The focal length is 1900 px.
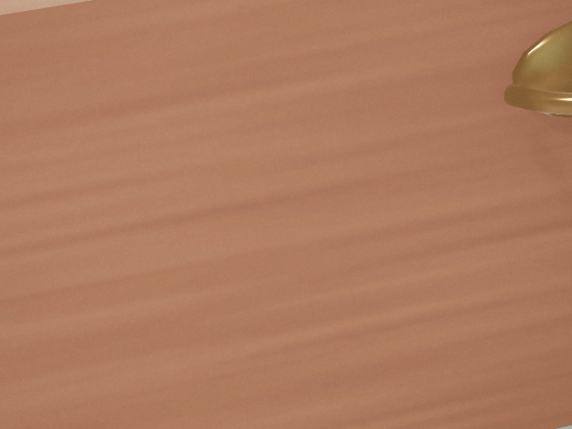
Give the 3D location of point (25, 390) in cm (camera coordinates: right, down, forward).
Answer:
(-6.1, 4.1, 44.7)

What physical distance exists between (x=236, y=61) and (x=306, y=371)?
0.265 ft

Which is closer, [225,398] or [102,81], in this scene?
[102,81]

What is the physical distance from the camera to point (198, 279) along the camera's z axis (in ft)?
1.482

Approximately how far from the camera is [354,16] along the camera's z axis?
44.4cm

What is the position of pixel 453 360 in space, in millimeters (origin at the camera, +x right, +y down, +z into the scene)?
(42, 37, 478)

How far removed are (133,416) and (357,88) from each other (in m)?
0.095

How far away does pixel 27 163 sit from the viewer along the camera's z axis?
431mm

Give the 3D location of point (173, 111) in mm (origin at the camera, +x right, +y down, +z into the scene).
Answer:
(-26, -24, 438)

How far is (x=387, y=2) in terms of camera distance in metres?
0.445

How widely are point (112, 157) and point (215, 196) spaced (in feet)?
0.089

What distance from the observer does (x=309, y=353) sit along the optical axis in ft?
1.529

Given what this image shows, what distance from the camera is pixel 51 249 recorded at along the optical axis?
43.9cm

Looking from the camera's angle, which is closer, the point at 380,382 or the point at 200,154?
the point at 200,154

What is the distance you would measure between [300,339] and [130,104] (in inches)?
2.93

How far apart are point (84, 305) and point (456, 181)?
0.095 m

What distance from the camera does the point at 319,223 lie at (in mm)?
457

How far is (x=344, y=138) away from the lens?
452 mm

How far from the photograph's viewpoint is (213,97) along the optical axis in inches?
17.31
